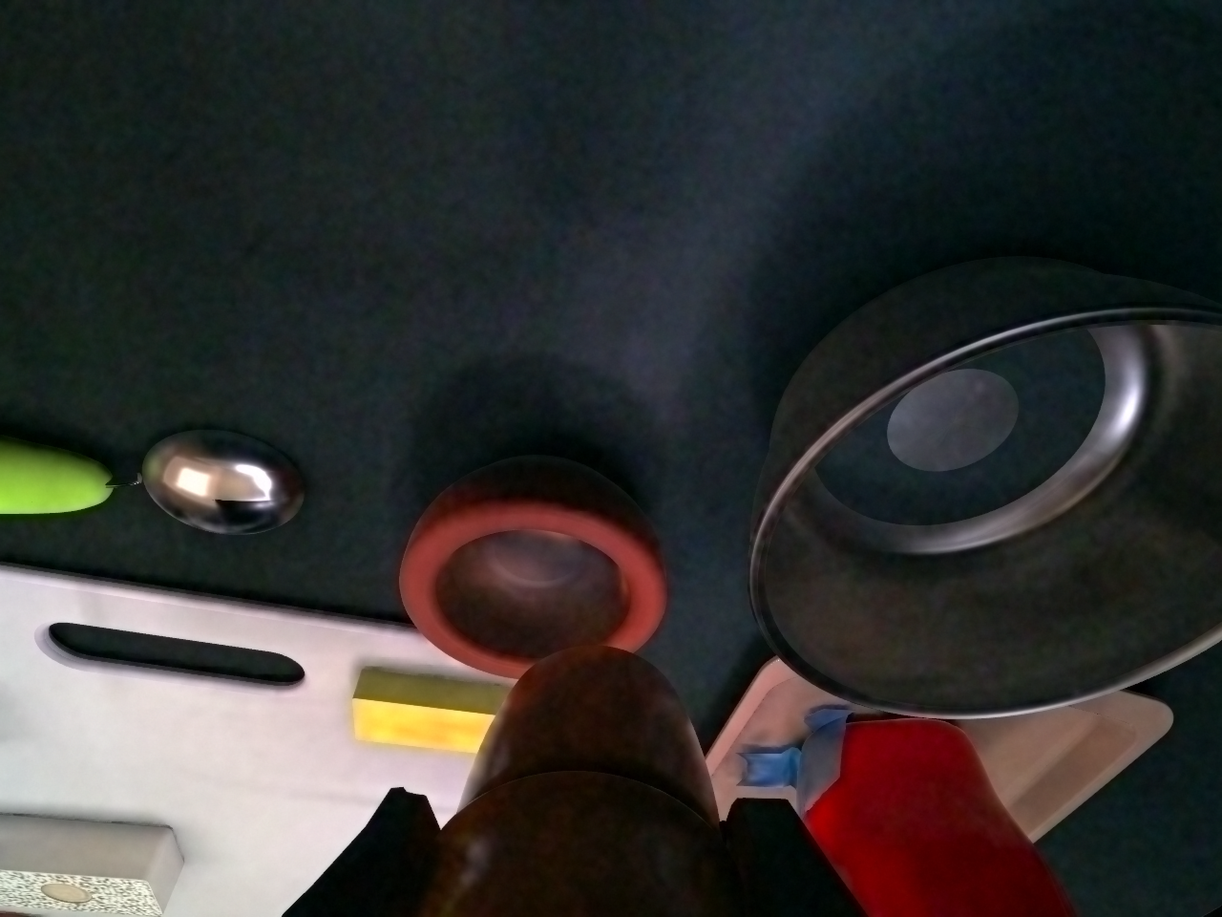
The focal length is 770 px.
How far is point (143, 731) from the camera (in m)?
0.281
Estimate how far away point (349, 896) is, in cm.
8.2
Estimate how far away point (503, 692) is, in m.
0.259
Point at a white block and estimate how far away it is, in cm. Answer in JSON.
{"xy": [95, 880], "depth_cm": 30.8}
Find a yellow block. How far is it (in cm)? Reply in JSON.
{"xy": [447, 719], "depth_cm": 25.4}
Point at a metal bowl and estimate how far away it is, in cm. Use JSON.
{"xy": [1140, 527], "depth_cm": 19.6}
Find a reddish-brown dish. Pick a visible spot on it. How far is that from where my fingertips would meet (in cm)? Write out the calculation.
Where the fingertips would meet: at (583, 808), depth ≈ 10.1 cm
Reddish-brown dish: at (530, 592), depth ≈ 22.1 cm
Ahead = object depth - fingertip depth = 22.1 - 10.1 = 12.0 cm
Right of the fingertips ≈ -2.0 cm
Down from the fingertips ≈ -0.8 cm
Straight-line distance = sqrt(ahead^2 + right^2 + down^2) = sqrt(12.0^2 + (-2.0)^2 + (-0.8)^2) = 12.2 cm
